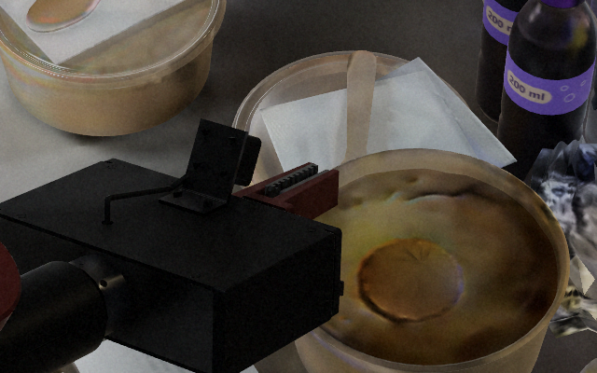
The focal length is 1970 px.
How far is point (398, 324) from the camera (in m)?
0.950
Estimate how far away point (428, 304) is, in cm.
95.6
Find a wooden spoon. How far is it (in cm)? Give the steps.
Pixel: (358, 132)
Edge pixels: (347, 107), (371, 109)
Span in pixels = √((371 - 347)² + (109 - 107)²) = 24 px
True span ≈ 1.4 cm
Depth = focal length × true span / span in pixels = 1970 × 1.4 / 24 = 114.9 cm
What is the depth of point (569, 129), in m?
1.122
